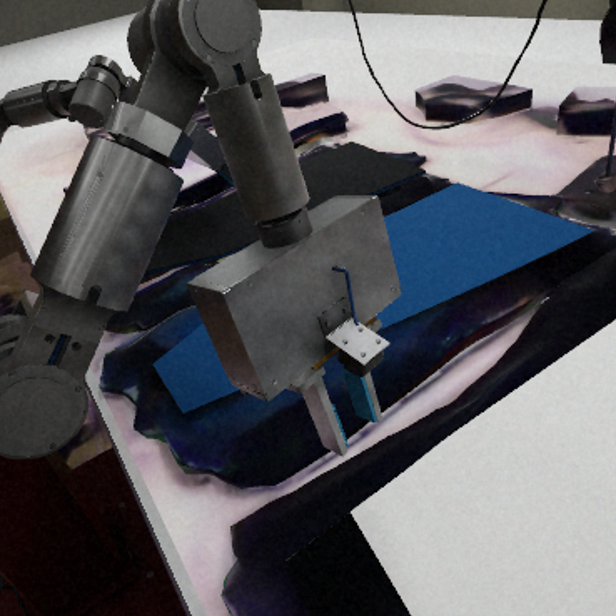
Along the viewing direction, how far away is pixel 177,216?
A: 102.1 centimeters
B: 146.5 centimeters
A: 102.1 centimeters

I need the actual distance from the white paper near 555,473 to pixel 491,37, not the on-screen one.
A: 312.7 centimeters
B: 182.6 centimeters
B: 182.6 centimeters

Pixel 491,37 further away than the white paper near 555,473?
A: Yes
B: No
A: Yes

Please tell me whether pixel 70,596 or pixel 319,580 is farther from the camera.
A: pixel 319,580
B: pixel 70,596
B: pixel 70,596

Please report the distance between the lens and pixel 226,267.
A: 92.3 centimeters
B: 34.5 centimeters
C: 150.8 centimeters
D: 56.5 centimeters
B: 34.5 centimeters

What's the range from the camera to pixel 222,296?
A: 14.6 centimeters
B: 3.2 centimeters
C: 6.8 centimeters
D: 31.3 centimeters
D: 31.3 centimeters

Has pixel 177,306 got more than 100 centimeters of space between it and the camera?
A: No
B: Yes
A: No

